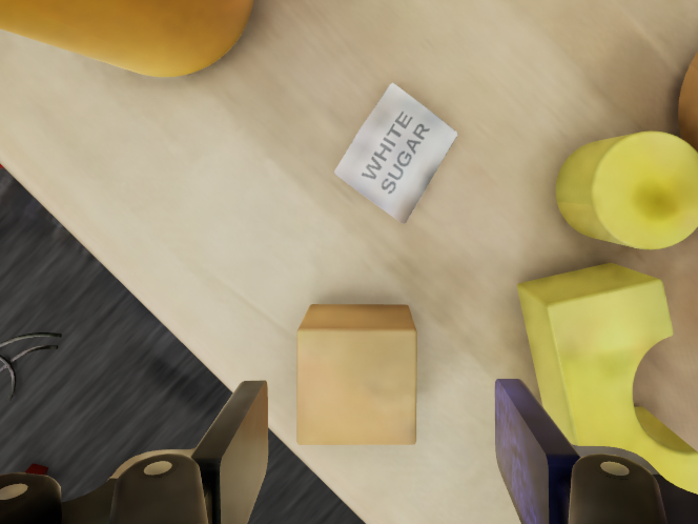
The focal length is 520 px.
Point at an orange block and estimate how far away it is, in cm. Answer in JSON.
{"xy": [366, 401], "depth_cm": 16.3}
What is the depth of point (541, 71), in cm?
19.7
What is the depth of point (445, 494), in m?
0.200
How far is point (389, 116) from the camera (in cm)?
19.4
